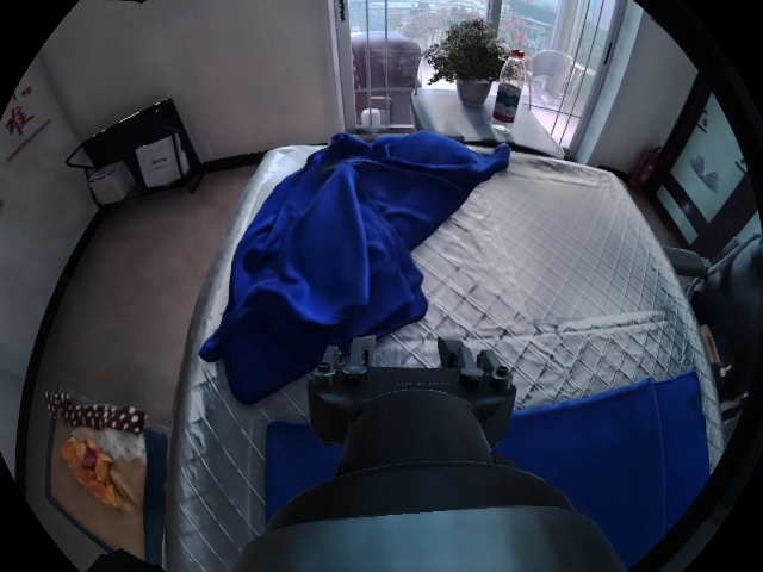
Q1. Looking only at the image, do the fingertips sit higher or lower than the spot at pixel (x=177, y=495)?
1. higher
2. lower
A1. 1. higher

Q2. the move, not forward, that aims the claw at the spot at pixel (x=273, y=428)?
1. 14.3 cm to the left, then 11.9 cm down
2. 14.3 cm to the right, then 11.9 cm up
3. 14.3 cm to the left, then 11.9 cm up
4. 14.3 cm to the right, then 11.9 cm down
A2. 1. 14.3 cm to the left, then 11.9 cm down

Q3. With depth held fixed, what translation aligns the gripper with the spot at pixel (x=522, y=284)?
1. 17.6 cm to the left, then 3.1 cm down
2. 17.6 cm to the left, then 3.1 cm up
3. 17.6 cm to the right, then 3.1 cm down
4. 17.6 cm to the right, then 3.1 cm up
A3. 4. 17.6 cm to the right, then 3.1 cm up

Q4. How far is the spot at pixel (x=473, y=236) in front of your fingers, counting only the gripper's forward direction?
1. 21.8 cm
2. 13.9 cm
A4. 1. 21.8 cm

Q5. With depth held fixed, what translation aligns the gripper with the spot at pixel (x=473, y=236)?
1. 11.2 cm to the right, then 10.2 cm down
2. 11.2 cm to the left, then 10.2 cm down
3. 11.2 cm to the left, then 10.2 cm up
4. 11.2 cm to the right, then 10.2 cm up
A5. 4. 11.2 cm to the right, then 10.2 cm up

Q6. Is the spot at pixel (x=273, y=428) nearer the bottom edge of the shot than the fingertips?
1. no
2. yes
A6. 2. yes

